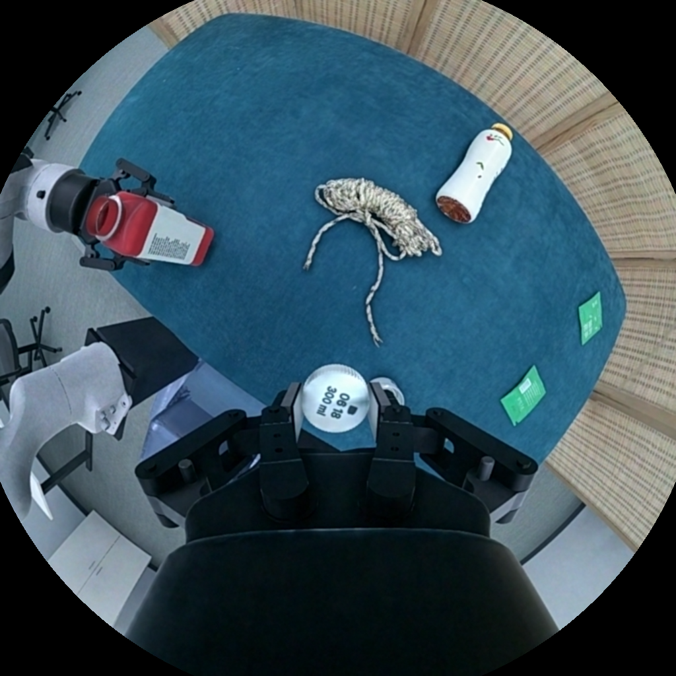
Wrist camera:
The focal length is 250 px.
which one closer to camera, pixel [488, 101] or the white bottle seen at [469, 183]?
the white bottle seen at [469, 183]
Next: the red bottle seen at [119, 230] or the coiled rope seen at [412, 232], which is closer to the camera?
the red bottle
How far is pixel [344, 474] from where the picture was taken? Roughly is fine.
about 7 cm
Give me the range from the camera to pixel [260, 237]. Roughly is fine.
about 34 cm
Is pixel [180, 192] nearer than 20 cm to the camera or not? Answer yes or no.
no
